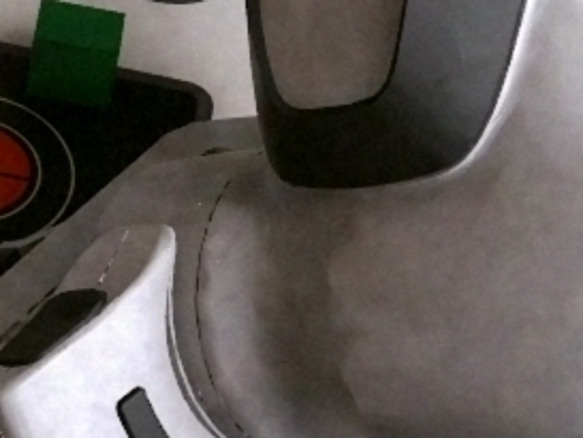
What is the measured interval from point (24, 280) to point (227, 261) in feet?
0.365

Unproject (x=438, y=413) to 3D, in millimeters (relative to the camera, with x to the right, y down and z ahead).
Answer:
(33, 44, 319)

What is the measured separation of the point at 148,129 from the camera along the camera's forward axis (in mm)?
632

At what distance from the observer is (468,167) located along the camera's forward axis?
0.312m

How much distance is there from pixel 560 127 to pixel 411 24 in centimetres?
3.8

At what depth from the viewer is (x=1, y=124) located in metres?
0.611

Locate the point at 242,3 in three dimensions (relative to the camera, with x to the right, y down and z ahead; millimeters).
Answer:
(-25, -109, 706)

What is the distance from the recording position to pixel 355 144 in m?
0.319

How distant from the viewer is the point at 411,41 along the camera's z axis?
1.004 feet

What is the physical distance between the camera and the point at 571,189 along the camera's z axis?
0.976ft

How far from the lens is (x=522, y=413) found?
1.006 feet

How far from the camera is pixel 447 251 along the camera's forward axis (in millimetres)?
310

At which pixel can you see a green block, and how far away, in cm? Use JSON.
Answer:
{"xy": [62, 41], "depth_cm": 60.1}
